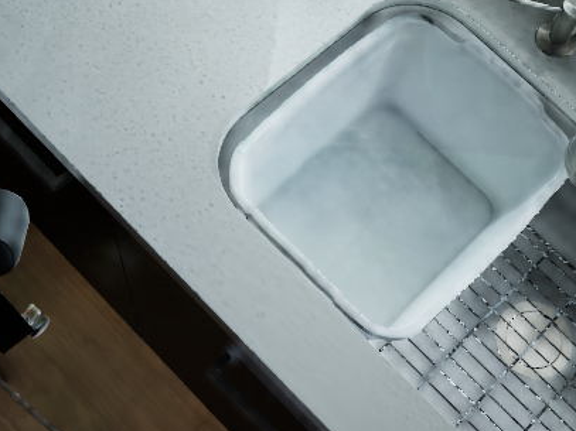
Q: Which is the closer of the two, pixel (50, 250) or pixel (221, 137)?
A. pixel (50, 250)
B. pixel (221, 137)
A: B.
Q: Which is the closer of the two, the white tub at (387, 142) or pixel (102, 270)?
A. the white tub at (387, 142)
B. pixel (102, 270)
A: A.
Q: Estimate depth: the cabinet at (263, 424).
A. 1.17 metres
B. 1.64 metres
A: A.
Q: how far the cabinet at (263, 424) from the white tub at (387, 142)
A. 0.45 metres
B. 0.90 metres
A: A.
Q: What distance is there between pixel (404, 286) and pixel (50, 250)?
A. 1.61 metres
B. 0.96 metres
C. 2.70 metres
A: B.
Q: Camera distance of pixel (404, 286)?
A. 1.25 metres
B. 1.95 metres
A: A.
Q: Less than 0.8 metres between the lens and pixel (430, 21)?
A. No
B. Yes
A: A.
